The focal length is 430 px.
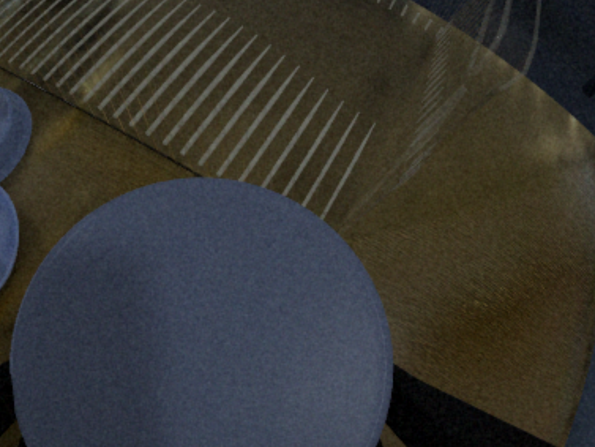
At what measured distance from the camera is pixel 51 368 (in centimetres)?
6.2

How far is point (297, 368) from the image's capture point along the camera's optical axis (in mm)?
73

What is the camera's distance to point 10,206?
0.653 ft

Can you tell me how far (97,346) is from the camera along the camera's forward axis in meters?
0.066

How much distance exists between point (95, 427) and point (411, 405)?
5.8 cm

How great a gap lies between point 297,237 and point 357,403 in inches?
1.28

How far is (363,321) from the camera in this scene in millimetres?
78

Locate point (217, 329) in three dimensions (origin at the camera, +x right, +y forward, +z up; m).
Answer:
(-0.014, 0.072, -0.018)

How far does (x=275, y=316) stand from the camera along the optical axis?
2.95 inches

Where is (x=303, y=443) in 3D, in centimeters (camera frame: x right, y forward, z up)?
(0.2, 6.8, -3.8)

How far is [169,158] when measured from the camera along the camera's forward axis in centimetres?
24.0

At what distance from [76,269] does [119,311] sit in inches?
0.45

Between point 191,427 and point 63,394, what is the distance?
0.023 metres

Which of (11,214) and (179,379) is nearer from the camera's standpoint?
(179,379)

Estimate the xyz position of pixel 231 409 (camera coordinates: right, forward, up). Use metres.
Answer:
(-0.010, 0.068, -0.031)

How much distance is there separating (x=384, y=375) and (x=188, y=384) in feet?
0.116

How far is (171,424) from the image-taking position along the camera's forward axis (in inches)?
2.53

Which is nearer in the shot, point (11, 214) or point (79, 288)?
point (79, 288)

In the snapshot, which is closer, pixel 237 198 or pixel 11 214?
pixel 237 198

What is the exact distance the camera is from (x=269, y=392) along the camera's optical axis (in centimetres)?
7.0
